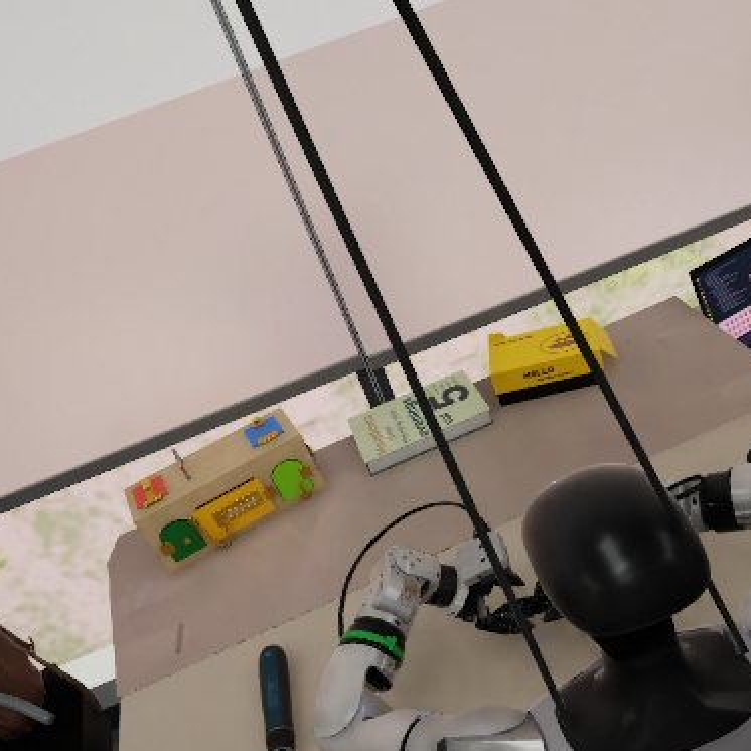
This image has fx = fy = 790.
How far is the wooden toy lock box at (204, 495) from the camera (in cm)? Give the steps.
Actual span ≈ 30.4 cm
Opposite edges: (142, 533), (301, 437)
Span in pixels = √((301 − 142)² + (533 − 437)²) = 186 px
Depth = focal length × actual span / span in pixels = 790 × 30.4 / 186 = 129.1 cm
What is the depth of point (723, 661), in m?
0.613
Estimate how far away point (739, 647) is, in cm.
59.0
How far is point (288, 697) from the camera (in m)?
1.071
